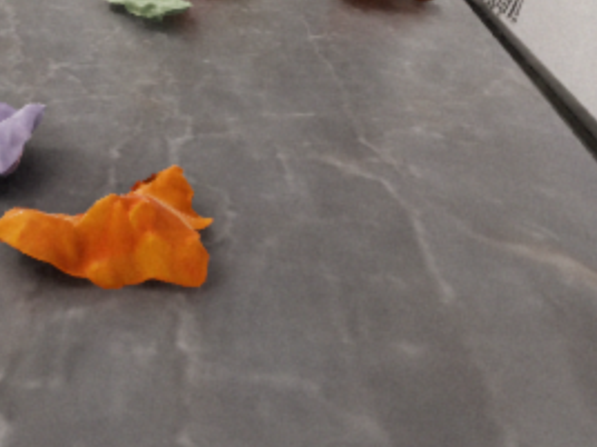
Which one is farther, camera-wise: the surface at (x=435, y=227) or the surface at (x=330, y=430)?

the surface at (x=435, y=227)

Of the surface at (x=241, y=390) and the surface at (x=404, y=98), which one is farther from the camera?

the surface at (x=404, y=98)

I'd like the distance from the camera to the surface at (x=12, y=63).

9.7 inches

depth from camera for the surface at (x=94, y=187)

7.3 inches

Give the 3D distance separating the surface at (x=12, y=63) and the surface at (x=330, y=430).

8.1 inches

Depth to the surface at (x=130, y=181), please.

7.5 inches

